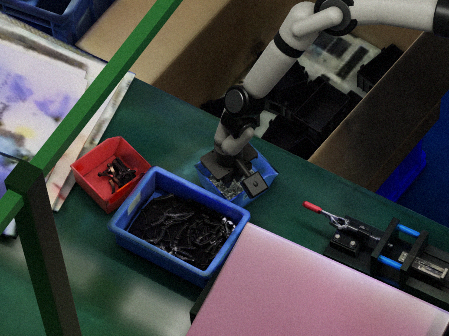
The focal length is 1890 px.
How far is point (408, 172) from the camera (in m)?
4.788
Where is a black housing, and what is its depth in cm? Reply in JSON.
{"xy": [334, 105], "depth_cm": 447.1}
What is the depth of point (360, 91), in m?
4.564
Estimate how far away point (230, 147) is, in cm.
372.9
